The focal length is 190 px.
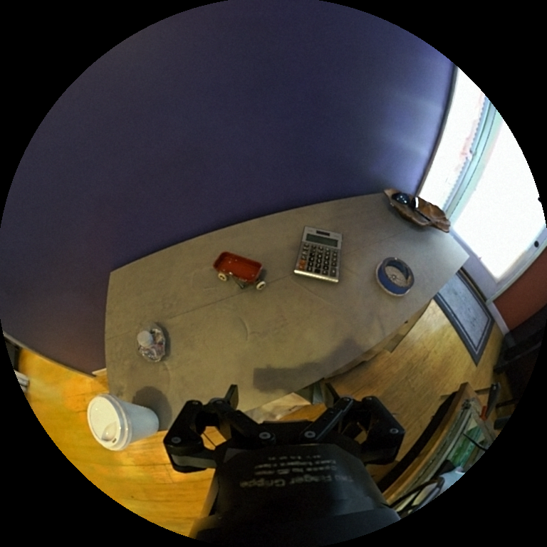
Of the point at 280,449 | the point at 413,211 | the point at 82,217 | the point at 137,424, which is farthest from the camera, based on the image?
the point at 413,211

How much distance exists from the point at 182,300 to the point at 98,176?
351mm

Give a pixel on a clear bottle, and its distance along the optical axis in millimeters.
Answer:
(157, 333), 308 millimeters

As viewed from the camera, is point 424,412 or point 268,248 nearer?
point 268,248

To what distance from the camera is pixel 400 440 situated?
0.201ft

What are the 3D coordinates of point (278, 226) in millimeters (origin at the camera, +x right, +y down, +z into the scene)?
(13, -132, 519)

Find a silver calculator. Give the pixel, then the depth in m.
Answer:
(323, 255), 0.436 m

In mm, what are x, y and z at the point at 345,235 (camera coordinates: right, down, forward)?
(200, -106, 501)

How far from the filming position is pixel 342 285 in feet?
1.325

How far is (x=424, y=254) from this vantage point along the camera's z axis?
46.5 centimetres

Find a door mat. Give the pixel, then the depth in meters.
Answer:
(450, 297), 1.189 meters

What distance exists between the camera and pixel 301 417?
80.1 cm

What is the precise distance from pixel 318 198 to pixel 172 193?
1.512 ft

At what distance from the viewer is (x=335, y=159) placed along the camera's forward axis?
50.8 centimetres

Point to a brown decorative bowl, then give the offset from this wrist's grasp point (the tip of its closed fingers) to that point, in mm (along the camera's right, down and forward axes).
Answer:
(410,213), offset (517, -351, 398)

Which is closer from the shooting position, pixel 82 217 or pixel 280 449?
pixel 280 449

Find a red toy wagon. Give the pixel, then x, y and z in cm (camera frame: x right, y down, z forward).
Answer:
(242, 267), at (-6.6, -1.3, 40.1)

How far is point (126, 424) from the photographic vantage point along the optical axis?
0.462 feet

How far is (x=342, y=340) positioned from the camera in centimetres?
33.0

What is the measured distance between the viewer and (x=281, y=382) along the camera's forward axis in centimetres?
28.8

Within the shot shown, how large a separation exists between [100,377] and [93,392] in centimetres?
14.7

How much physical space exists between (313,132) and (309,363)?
55.1 centimetres

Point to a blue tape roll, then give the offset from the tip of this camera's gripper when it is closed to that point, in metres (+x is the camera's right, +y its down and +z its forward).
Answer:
(392,261), offset (0.290, -0.151, 0.235)
